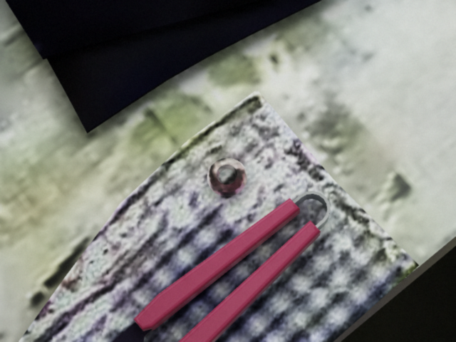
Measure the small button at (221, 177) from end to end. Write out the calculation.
Actual size: about 1.3 cm
Edge pixels: (207, 177), (247, 177)
Apparent size = 247 - 207 = 40 px
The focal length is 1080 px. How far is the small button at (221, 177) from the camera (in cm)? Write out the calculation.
Depth = focal length * actual size / apparent size = 1080 * 1.3 / 40 = 35.1 cm
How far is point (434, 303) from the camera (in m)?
1.11
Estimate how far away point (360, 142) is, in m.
0.37
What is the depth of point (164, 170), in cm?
36.7
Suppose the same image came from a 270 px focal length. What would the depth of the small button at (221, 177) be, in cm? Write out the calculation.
Depth = focal length * actual size / apparent size = 270 * 1.3 / 40 = 8.8 cm
